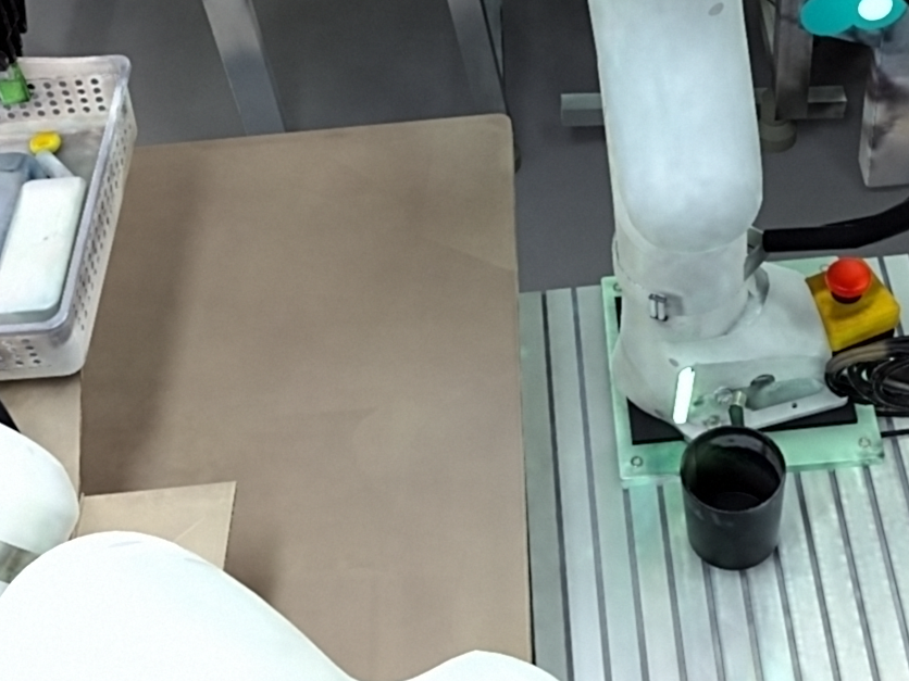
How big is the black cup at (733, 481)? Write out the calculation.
True span ≈ 12.7 cm
Edge pixels: (733, 424), (733, 571)
Apparent span = 571 - 424 = 147 px
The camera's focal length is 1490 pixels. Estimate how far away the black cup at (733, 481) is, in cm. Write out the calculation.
Distance = focal length × true span / apparent span = 1490 × 12.7 / 147 = 128.7 cm
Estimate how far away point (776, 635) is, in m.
1.23
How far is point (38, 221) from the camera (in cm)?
113.3
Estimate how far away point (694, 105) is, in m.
1.05
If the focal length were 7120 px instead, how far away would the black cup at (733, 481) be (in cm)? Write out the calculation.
Distance = focal length × true span / apparent span = 7120 × 12.7 / 147 = 615.1 cm
